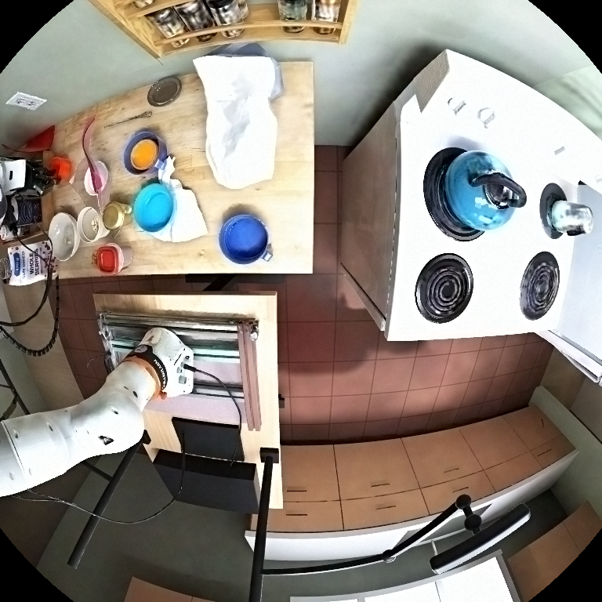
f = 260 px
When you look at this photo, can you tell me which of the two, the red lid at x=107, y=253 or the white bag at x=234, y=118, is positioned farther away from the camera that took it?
The red lid.
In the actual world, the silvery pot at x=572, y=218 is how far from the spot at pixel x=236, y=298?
My estimate is 103.2 centimetres.
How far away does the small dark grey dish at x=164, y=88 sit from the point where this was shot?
I'd estimate 43.5 centimetres.
